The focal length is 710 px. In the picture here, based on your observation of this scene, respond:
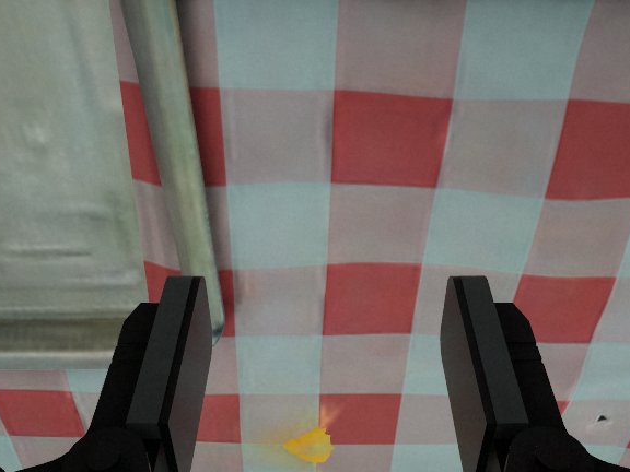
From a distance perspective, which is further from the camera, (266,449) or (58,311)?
(266,449)

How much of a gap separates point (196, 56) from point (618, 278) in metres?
0.19

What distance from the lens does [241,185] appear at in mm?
267

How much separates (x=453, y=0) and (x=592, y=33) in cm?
4.8

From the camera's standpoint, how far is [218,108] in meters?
0.25

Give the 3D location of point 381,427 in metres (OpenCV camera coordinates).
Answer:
(0.033, 0.097, 0.357)

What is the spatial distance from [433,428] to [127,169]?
0.20 meters

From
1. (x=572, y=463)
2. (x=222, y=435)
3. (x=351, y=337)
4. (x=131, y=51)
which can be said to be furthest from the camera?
(x=222, y=435)

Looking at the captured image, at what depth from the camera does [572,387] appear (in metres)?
0.33

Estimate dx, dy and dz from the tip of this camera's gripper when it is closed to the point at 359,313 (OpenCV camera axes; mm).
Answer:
(17, 16, 166)

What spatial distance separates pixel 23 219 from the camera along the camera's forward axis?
282 mm

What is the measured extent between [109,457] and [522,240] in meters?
0.21

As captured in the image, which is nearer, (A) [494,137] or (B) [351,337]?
(A) [494,137]

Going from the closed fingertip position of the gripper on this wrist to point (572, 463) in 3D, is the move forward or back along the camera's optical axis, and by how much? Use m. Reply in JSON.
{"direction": "back", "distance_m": 0.040}

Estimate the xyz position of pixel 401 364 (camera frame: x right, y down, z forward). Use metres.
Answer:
(0.040, 0.060, 0.329)

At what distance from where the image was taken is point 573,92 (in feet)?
0.79

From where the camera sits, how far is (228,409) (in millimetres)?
347

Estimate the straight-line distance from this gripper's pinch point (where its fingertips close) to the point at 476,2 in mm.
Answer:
131

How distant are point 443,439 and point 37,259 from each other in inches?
8.47

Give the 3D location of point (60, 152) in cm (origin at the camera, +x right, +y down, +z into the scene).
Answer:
(-9.3, -3.1, 26.2)

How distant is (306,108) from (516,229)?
9.6 cm

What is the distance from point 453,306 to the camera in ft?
0.45

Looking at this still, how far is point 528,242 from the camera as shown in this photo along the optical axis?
0.919ft

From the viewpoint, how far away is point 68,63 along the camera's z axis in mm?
240

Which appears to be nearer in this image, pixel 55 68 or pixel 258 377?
pixel 55 68

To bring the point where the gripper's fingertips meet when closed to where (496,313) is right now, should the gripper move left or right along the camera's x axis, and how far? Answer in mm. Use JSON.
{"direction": "right", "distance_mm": 31}

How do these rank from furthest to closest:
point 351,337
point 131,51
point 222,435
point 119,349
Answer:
1. point 222,435
2. point 351,337
3. point 131,51
4. point 119,349
